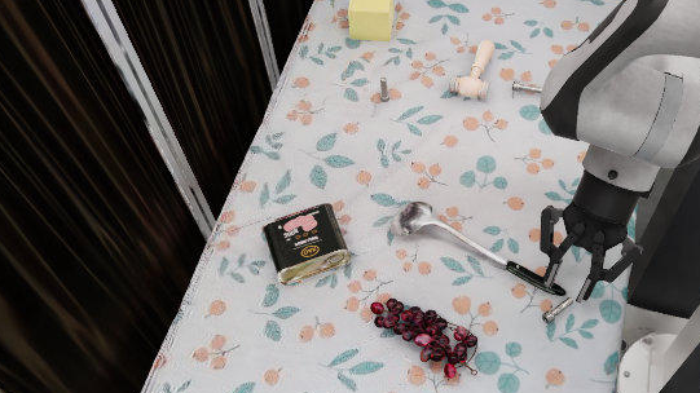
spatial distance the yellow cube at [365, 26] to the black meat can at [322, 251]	45 cm
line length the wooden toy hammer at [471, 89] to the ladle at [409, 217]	27 cm
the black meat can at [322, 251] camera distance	104 cm
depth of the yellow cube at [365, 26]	128 cm
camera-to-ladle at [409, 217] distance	105 cm
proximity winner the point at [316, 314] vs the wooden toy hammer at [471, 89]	the point at [316, 314]
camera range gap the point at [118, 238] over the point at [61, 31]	29 cm
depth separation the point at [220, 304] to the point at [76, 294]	25 cm
